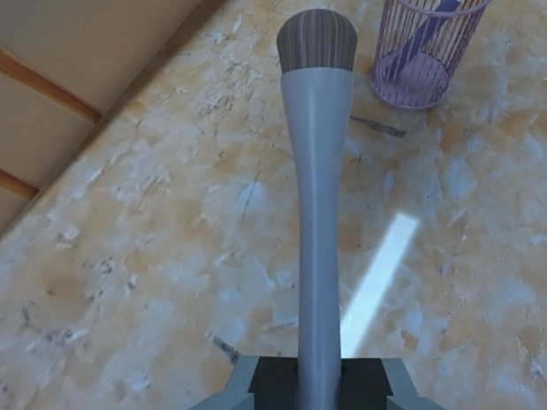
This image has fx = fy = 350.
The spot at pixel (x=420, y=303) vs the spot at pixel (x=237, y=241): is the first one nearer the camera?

yes

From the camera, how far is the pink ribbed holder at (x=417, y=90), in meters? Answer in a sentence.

In this image, the depth of the pink ribbed holder at (x=417, y=90) is roughly 0.32 meters.

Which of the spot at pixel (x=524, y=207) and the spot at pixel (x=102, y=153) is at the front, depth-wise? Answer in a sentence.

Of the spot at pixel (x=102, y=153) and the spot at pixel (x=524, y=207), the one nearer the lens is the spot at pixel (x=524, y=207).

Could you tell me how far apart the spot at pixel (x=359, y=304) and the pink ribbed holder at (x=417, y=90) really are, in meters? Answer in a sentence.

The 3D distance between the spot at pixel (x=359, y=304) and the pink ribbed holder at (x=417, y=90) comes to 0.21 meters.

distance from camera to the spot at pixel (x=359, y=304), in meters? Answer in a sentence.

The estimated depth of the spot at pixel (x=359, y=304) from the camera is 0.25 meters.

